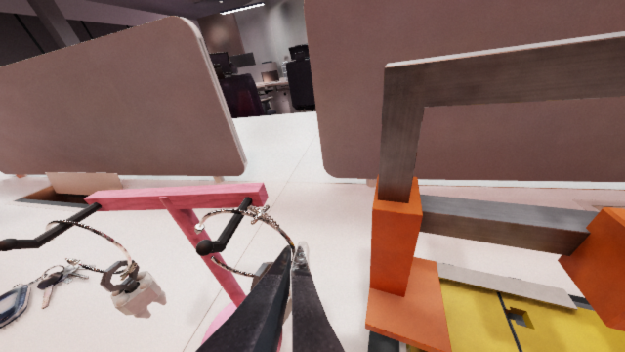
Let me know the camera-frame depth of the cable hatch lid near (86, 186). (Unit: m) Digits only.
0.611
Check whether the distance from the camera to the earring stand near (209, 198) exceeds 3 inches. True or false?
True.
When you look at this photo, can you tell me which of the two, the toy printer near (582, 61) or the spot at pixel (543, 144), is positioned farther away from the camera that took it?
spot at pixel (543, 144)
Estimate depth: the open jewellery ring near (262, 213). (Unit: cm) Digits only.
8.6
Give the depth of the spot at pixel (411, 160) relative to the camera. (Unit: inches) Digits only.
3.5
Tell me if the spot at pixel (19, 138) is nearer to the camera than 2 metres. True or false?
True.
